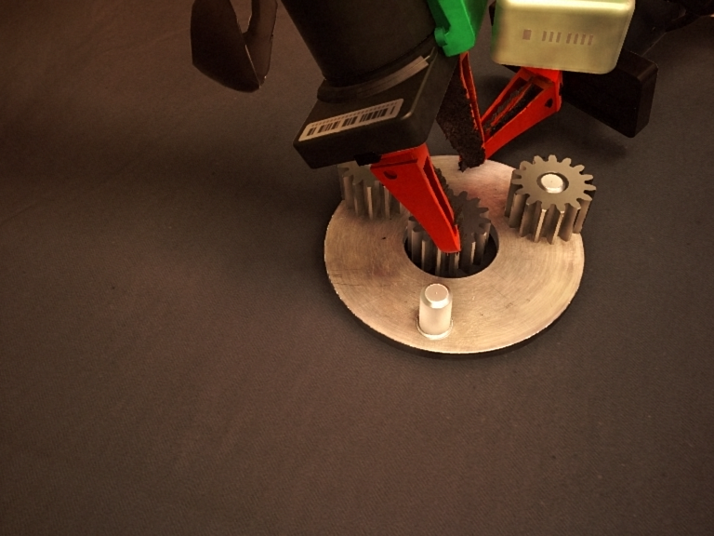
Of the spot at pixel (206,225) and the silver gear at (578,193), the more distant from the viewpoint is the spot at pixel (206,225).
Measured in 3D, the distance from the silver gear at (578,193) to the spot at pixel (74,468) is 271 mm.
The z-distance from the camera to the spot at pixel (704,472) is 230 mm.
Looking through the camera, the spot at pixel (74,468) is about 251 mm away.
